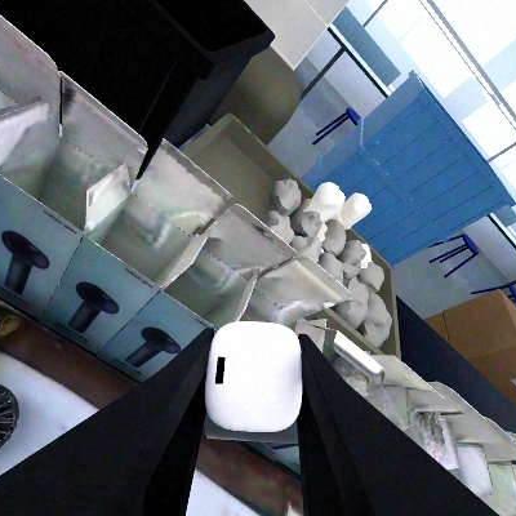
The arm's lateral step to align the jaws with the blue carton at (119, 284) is 4.8 inches to the left.
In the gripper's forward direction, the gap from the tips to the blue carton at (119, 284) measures 5.2 inches.
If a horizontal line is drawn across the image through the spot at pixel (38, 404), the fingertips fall above it.
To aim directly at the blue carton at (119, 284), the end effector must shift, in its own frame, down.
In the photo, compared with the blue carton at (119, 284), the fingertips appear lower.
